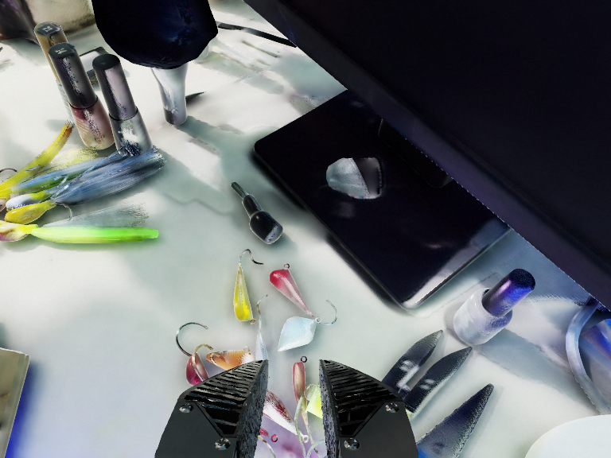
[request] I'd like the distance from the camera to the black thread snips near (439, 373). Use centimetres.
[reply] around 29.1 centimetres
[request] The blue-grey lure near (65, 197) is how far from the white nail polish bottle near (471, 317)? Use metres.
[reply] around 0.310 metres
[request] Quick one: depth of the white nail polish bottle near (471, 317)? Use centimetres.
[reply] around 28.6 centimetres
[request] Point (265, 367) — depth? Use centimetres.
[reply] around 19.5 centimetres
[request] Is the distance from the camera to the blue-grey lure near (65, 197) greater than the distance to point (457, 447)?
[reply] yes
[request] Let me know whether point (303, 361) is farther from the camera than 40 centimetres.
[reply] no
